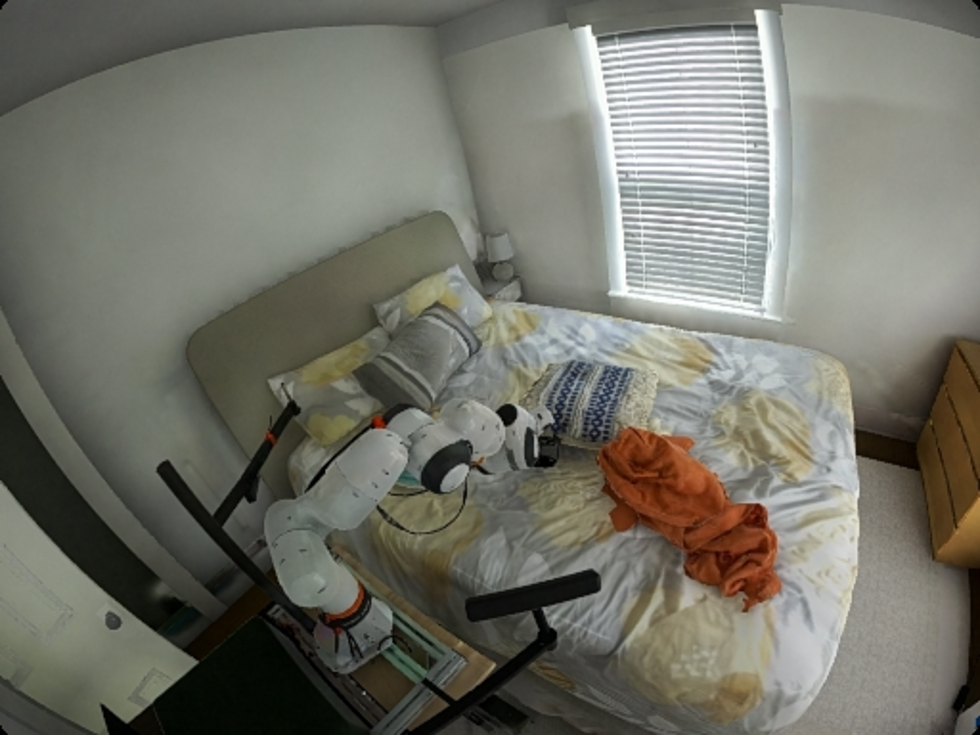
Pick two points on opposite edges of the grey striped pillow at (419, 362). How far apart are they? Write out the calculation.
Real size ≈ 31.1 cm
Endpoints: (396, 335), (441, 388)
Size in pixels = sqrt((441 - 396)^2 + (388 - 335)^2) = 70 px
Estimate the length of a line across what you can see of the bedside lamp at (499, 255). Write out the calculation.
Real size ≈ 35.2 cm
Endpoints: (496, 231), (504, 281)
Size in pixels = sqrt((504 - 496)^2 + (281 - 231)^2) = 51 px
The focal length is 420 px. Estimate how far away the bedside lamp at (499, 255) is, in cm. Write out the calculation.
Distance = focal length * real size / size in pixels = 420 * 35.2 / 51 = 289.9 cm
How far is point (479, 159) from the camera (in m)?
2.516
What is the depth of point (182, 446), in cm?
148.0
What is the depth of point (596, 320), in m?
2.099
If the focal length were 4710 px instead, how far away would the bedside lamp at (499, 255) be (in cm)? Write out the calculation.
Distance = focal length * real size / size in pixels = 4710 * 35.2 / 51 = 3250.8 cm
